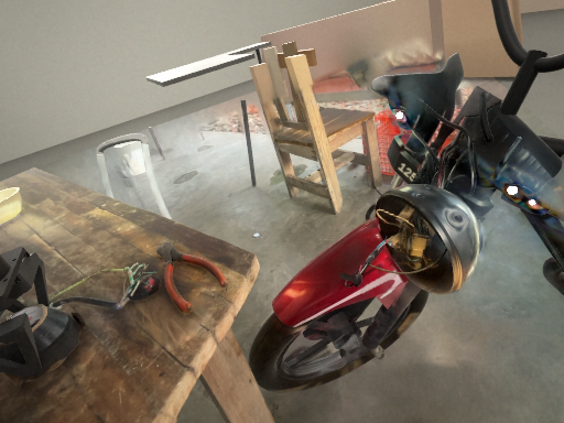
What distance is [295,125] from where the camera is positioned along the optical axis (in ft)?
6.789

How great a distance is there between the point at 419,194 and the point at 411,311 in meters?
0.706

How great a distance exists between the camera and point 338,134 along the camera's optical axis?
6.313 feet

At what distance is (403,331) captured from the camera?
1138mm

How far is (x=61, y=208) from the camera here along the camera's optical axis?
0.818 m

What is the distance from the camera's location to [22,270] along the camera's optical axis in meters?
0.350

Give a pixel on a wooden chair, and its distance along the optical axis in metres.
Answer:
(307, 136), 1.969 metres

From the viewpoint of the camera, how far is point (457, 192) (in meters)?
0.566

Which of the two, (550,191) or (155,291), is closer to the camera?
(155,291)

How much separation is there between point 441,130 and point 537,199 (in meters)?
0.218

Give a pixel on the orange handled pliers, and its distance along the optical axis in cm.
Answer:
(167, 252), 50.9 cm

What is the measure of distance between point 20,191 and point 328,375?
1200 millimetres

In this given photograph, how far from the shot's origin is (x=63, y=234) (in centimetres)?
68.4

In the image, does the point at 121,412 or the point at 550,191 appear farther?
the point at 550,191

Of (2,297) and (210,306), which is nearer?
(2,297)

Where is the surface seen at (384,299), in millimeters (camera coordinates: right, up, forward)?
(232, -197, 734)

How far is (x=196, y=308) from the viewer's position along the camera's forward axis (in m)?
0.401

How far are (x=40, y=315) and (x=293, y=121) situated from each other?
6.144 feet

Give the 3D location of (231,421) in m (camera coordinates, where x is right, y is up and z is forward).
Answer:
(-0.100, -0.417, 0.648)
